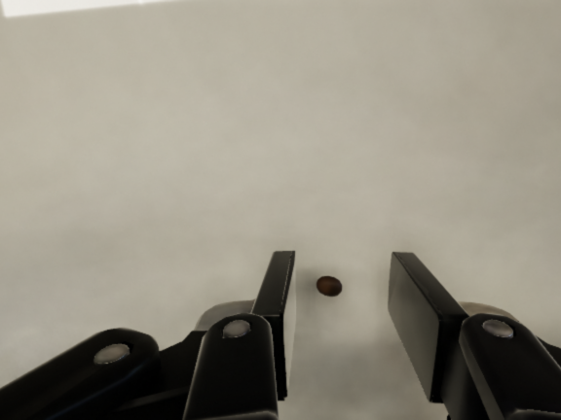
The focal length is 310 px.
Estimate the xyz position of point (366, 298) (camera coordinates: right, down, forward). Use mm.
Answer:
(34, 35, 120)

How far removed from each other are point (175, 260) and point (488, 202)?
121mm

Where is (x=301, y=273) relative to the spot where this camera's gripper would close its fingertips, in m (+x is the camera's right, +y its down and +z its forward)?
(-0.012, 0.003, 0.022)

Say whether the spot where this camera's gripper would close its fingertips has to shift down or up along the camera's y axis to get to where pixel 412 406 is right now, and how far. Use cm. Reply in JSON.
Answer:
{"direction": "down", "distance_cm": 6.0}

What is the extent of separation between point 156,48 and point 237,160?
0.05 meters

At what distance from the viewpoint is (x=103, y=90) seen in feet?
0.39

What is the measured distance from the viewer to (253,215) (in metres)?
0.12

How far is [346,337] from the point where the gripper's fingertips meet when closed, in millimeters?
38

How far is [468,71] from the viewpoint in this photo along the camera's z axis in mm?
104

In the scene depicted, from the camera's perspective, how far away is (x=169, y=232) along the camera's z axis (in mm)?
125

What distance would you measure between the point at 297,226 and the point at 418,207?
0.151 feet

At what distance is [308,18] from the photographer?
0.11 m

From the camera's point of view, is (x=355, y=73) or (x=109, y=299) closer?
(x=355, y=73)

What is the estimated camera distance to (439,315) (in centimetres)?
6.0

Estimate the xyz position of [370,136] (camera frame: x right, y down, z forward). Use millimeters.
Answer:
(33, -27, 111)

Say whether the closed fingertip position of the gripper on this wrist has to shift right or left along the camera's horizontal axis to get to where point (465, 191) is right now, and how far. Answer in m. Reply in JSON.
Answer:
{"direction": "right", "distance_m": 0.049}

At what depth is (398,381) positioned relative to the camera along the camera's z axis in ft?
0.41

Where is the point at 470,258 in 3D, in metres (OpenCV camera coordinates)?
(0.074, 0.019, 0.114)

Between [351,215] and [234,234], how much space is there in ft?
0.15

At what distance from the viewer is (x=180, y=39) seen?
0.11 m

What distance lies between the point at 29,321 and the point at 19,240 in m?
0.03

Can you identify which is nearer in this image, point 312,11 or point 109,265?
point 312,11

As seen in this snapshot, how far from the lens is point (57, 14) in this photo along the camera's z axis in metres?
0.12

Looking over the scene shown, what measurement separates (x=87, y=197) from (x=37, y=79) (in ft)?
0.15
